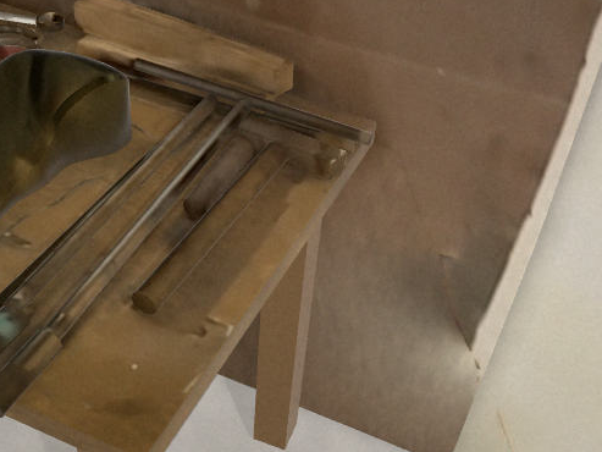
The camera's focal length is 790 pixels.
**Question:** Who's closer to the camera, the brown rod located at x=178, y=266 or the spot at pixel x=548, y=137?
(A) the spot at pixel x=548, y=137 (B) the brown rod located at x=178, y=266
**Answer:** (B) the brown rod located at x=178, y=266

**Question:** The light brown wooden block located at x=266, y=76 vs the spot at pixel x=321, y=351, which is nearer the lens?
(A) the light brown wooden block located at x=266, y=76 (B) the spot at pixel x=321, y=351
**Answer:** (A) the light brown wooden block located at x=266, y=76

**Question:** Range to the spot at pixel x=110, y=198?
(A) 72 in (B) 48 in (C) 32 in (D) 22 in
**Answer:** (D) 22 in

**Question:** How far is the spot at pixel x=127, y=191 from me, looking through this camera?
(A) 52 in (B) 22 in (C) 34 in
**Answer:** (B) 22 in

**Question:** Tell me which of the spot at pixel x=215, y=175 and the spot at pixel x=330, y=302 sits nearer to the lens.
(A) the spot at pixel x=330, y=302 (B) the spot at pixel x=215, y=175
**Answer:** (B) the spot at pixel x=215, y=175

